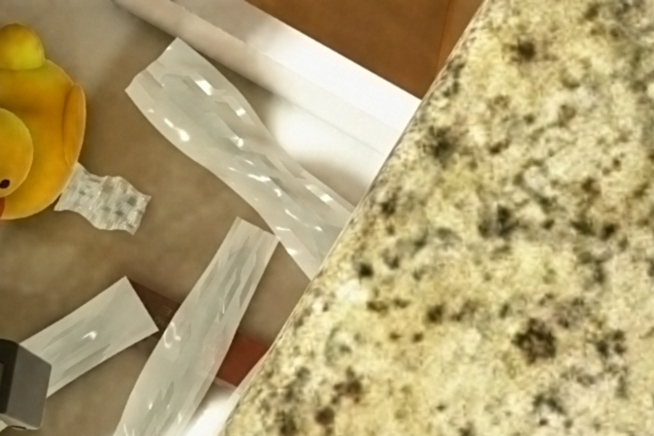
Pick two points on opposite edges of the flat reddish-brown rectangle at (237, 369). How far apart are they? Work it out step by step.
True span ≈ 2.4 cm
Endpoints: (228, 389), (252, 340)
Apparent span = √((252 − 228)² + (389 − 340)²) = 55 px
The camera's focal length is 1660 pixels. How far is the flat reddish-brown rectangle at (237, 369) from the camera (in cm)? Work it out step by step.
Depth = focal length × true span ÷ apparent span = 1660 × 2.4 ÷ 55 = 72.4 cm
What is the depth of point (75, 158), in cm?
72.9
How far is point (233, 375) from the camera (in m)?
0.73
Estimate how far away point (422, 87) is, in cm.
113.6
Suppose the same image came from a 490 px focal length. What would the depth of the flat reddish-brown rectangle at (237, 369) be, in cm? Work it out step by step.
Depth = focal length × true span ÷ apparent span = 490 × 2.4 ÷ 55 = 21.4 cm
